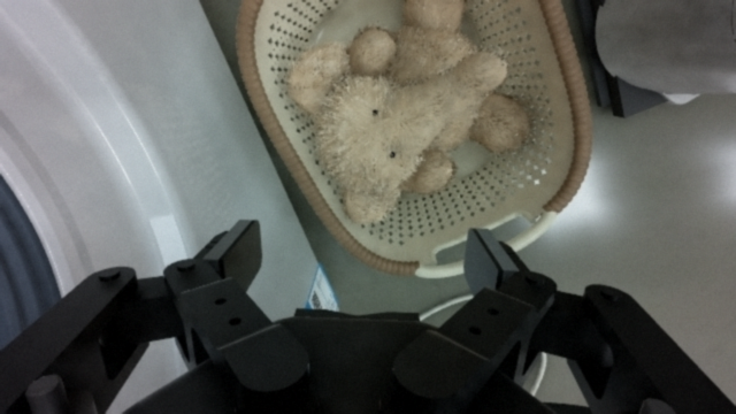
Judging from the image, how far is the surface at column 305, row 23 from the plush toy seen at column 355, row 92 (cm)? A rough figure will do. Leave out the unit.
13
For my depth test, please say which of the plush toy seen at column 355, row 92 and the surface at column 305, row 23 is the farther object.
surface at column 305, row 23
Which one's further back, the surface at column 454, row 301 or the surface at column 396, row 392?
surface at column 454, row 301
Say the depth of the surface at column 503, row 217. (in cm) A rough figure will do. Leave out the unit.
35
The surface at column 666, row 15 is how far from the camera (cm)? A rough figure will do. Leave out the unit.
31
Give me the depth of the surface at column 628, row 373. (in cm) A rough figure will do. Leave out the unit.
8
Checking: how far is the surface at column 351, row 25 from my camera right now (cm)? A rough figure will do. Leave out the unit.
41
